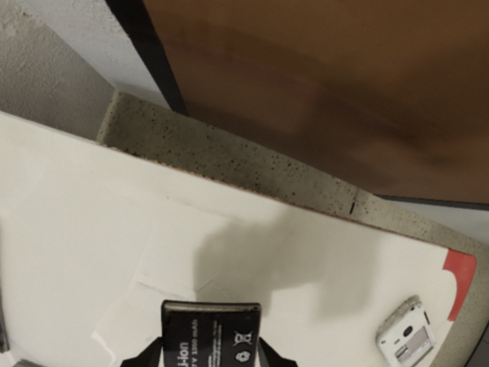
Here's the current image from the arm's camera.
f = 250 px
### Left or right: which way must the jaws travel to line up with the white phone at 395,341?
right

### Vertically, in the tool's frame, how far is it from the tool tip's line to the white phone at 395,341 (mm)?
down by 60

### How far forward is the white phone at 395,341, measured from the fingertips along where the gripper points (mm)?
35

